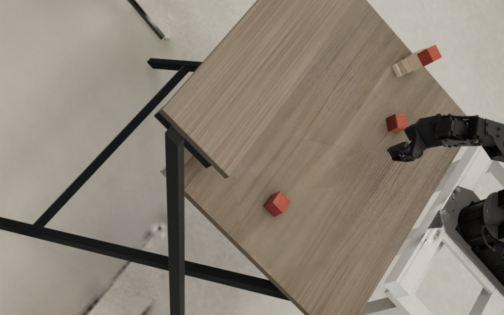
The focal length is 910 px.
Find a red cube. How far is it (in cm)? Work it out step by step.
Position in the image: (278, 200)
Endpoints: (269, 212), (284, 196)
Apparent size = sqrt((284 - 269)^2 + (212 - 196)^2) = 22 px
True size: about 4.1 cm
Depth = focal length * true size / apparent size = 910 * 4.1 / 22 = 169.6 cm
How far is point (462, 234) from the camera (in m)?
1.868
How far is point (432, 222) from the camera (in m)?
1.845
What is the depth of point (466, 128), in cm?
152.0
